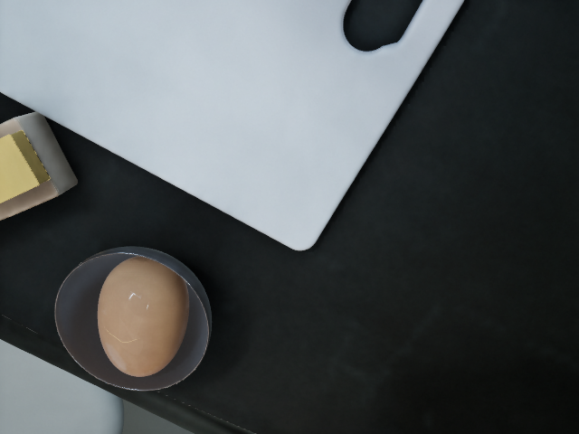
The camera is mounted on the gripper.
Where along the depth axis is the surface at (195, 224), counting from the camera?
~270 millimetres
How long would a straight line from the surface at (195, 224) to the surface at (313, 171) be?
~68 millimetres
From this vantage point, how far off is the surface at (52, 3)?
~233 millimetres
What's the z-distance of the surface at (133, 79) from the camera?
~241 millimetres
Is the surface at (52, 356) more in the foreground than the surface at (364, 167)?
no
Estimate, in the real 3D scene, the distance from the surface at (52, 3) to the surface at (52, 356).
~192 millimetres
